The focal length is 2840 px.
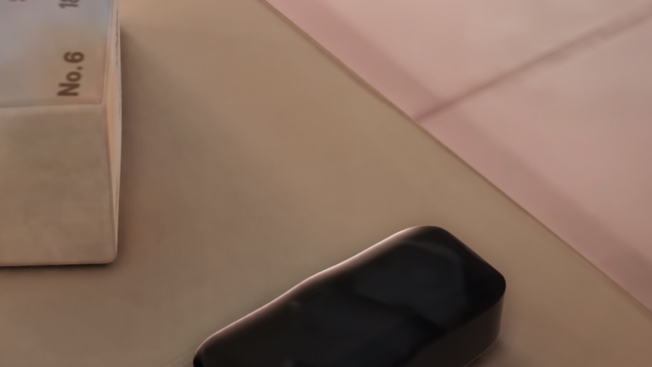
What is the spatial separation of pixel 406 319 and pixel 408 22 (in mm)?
930

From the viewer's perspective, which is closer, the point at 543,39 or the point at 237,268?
the point at 237,268

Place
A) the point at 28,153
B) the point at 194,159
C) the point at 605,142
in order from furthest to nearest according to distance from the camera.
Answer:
1. the point at 605,142
2. the point at 194,159
3. the point at 28,153

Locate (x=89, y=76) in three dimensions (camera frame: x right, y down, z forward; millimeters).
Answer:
(-81, -36, 969)

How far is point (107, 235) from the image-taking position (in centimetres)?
99.7

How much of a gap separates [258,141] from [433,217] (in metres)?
0.077

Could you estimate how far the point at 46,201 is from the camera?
3.232 ft

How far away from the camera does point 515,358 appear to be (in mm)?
978

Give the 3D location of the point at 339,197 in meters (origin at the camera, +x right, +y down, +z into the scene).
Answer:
(0.005, 0.005, 1.040)

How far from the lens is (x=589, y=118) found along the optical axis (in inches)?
70.71

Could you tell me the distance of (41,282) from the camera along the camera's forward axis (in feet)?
3.284

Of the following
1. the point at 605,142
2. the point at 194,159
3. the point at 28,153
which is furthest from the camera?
the point at 605,142

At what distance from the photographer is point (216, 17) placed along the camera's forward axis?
3.671ft

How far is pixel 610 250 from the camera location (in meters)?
1.703

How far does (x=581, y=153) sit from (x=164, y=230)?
778 millimetres

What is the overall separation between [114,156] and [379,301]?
4.57 inches

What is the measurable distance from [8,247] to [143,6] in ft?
0.527

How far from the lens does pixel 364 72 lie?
1826 mm

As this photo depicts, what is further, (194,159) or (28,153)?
(194,159)

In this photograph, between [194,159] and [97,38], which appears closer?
[97,38]

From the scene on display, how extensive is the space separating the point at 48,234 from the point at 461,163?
162 mm

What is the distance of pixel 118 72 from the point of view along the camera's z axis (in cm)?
104.2

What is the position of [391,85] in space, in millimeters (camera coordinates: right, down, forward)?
(42, -63, 1816)
